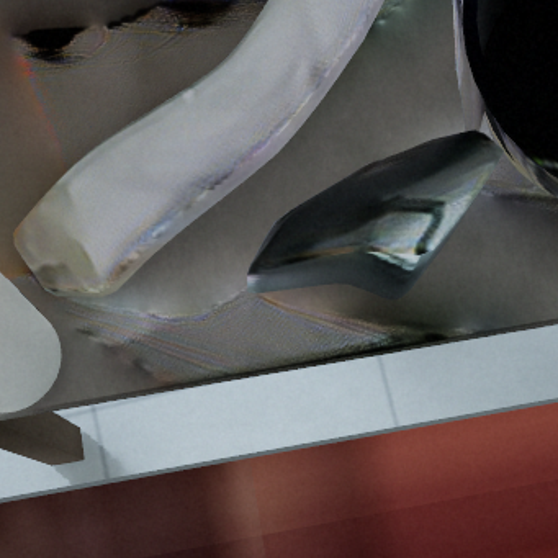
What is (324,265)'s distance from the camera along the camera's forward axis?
78.4 cm

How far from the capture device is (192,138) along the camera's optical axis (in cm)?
82.3

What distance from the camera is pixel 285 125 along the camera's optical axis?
2.682 feet

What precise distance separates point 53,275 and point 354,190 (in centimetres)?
21.6

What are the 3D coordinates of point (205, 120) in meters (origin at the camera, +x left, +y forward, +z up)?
(0.050, 0.826, 0.109)

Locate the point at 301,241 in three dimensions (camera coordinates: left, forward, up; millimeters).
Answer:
(-15, 765, 24)

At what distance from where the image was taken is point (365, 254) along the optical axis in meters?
0.746

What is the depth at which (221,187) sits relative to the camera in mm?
820

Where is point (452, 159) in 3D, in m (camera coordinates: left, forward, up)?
(-0.110, 0.749, 0.076)

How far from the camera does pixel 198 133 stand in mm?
823

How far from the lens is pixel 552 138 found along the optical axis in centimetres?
88.4

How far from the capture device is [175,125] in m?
0.828

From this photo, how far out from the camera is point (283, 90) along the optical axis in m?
0.819
